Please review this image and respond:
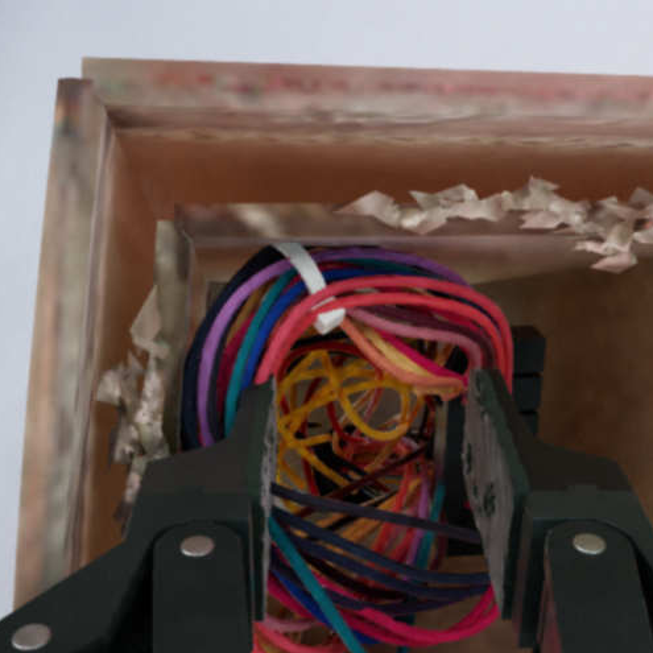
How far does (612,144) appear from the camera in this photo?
0.164 m

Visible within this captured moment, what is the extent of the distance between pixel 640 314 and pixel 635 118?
0.253ft

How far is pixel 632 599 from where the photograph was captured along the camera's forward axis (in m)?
0.109

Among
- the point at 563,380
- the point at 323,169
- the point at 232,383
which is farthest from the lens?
the point at 563,380

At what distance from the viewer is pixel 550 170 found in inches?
7.59

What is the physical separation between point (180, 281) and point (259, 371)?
2.0cm

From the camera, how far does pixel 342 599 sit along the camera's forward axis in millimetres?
157

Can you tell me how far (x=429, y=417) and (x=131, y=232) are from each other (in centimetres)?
8.5

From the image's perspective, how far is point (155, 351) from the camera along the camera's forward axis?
5.69 inches

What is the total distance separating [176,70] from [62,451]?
0.169ft

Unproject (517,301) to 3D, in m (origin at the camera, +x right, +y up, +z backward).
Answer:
(0.056, 0.007, -0.295)

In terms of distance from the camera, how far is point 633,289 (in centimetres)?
21.6

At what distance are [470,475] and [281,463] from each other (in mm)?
69

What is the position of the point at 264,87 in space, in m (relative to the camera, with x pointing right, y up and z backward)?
(-0.008, 0.031, -0.134)

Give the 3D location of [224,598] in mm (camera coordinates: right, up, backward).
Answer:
(-11, -30, -109)

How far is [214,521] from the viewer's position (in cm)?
12.3

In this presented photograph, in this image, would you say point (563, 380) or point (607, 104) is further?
point (563, 380)

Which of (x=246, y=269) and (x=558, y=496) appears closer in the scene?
(x=558, y=496)

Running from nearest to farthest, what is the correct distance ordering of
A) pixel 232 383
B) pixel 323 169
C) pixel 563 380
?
pixel 232 383
pixel 323 169
pixel 563 380

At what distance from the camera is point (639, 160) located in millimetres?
180

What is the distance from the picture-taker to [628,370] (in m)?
0.214

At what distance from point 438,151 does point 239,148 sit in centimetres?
3.3

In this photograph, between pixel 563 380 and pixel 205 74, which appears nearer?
pixel 205 74
